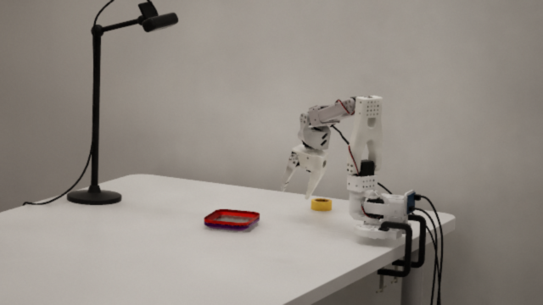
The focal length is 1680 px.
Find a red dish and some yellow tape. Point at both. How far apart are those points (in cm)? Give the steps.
Red dish: at (218, 215), depth ~ 322.5 cm
Yellow tape: at (327, 205), depth ~ 334.5 cm
Gap in the image plane ~ 21.3 cm
Depth gap = 334.5 - 322.5 = 12.0 cm
Straight-line distance = sqrt(gap in the image plane**2 + depth gap**2) = sqrt(21.3**2 + 12.0**2) = 24.4 cm
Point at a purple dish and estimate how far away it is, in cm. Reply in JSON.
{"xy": [218, 225], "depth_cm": 313.7}
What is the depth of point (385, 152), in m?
3.467
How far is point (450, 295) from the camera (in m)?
3.446
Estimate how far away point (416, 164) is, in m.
3.441
